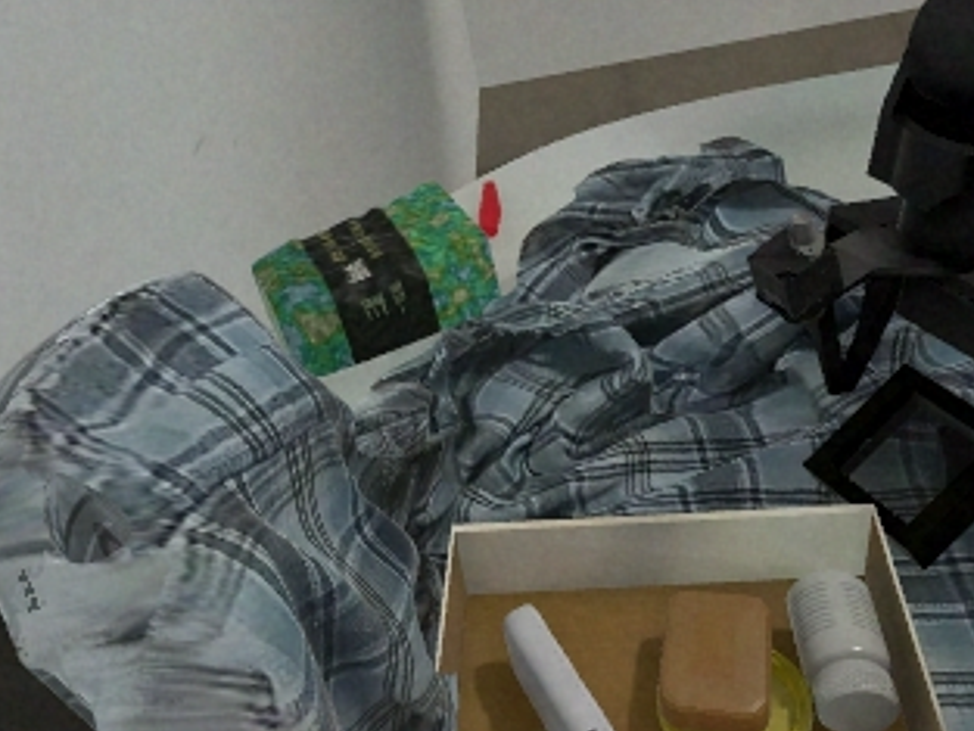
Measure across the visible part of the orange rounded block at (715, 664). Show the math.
Real span ≈ 4.3 cm
Edge pixels: (660, 664), (771, 664)
Span in the image = 771 - 660 = 111 px
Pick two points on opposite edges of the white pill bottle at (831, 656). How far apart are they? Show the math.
Real span ≈ 3.2 cm
Edge pixels: (803, 665), (883, 640)
Span in the image = sqrt((883 - 803)^2 + (665 - 640)^2) = 84 px
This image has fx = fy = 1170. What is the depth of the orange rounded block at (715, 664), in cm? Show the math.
Depth = focal length * real span / span in the image = 1170 * 4.3 / 111 = 45.3 cm
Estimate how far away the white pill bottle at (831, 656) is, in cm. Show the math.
Depth = focal length * real span / span in the image = 1170 * 3.2 / 84 = 44.6 cm
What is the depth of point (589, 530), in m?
0.529
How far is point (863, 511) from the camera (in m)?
0.501
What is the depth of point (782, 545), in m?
0.518
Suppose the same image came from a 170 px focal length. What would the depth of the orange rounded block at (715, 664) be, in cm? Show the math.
Depth = focal length * real span / span in the image = 170 * 4.3 / 111 = 6.6 cm
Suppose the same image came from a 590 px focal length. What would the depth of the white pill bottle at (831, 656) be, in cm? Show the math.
Depth = focal length * real span / span in the image = 590 * 3.2 / 84 = 22.5 cm
